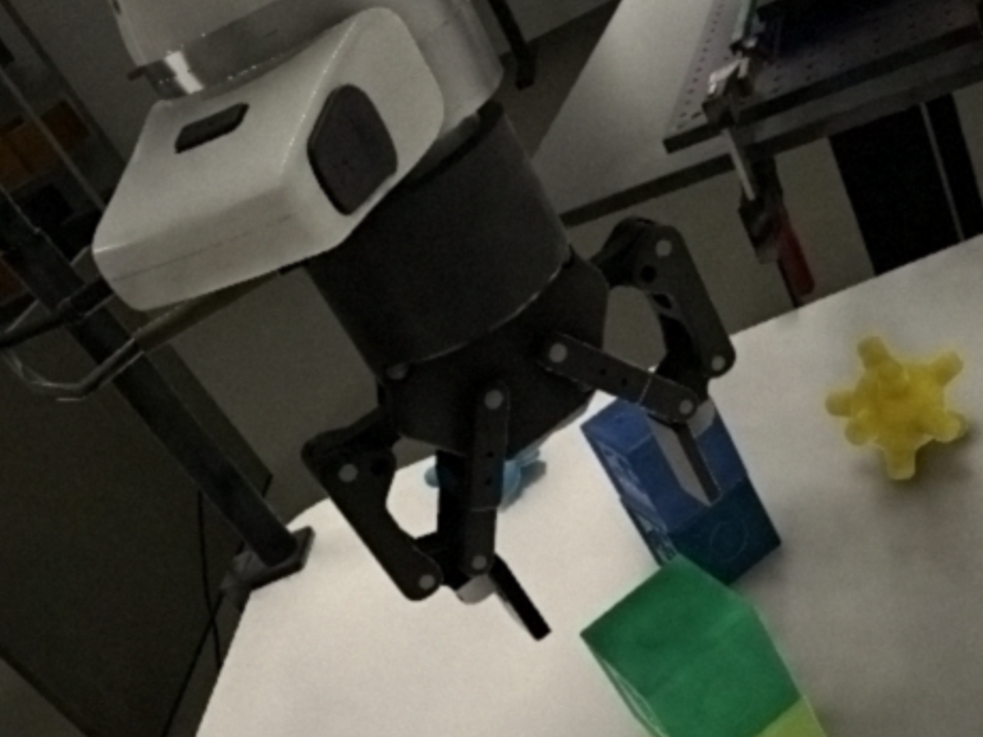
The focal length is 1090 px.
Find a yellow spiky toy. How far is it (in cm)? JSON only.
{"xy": [900, 405], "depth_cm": 56.6}
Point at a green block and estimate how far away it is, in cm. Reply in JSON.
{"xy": [702, 691], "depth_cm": 40.8}
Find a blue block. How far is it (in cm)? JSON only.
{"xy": [723, 535], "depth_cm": 57.5}
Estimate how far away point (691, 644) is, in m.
0.406
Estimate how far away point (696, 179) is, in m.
0.799
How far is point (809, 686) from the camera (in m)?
0.509
